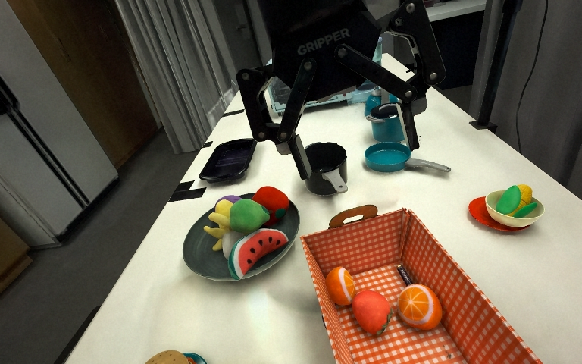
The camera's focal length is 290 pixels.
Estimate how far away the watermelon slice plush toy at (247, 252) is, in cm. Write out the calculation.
True size ~ 12.0 cm
Endpoints: (228, 268), (277, 229)
Size in pixels = sqrt((277 - 228)**2 + (268 - 229)**2) = 63 px
Depth = focal length * true size / size in pixels = 290 * 12.0 / 63 = 55.2 cm
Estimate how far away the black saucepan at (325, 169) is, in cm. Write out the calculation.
True size ~ 13.6 cm
Endpoints: (325, 142), (325, 195)
Size in pixels = 195 - 142 = 53 px
Depth = focal length * true size / size in pixels = 290 * 13.6 / 53 = 74.4 cm
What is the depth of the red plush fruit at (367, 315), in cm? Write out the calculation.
True size ~ 5.1 cm
Endpoints: (360, 326), (381, 295)
Size in pixels = sqrt((381 - 360)**2 + (326 - 295)**2) = 37 px
Depth = focal length * true size / size in pixels = 290 * 5.1 / 37 = 40.0 cm
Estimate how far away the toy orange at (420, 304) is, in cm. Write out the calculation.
True size ~ 5.5 cm
Endpoints: (410, 325), (429, 288)
Size in pixels = sqrt((429 - 410)**2 + (325 - 288)**2) = 42 px
Depth = focal length * true size / size in pixels = 290 * 5.5 / 42 = 38.0 cm
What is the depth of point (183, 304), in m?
0.517
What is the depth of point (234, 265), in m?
0.485
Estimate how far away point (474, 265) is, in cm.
45.8
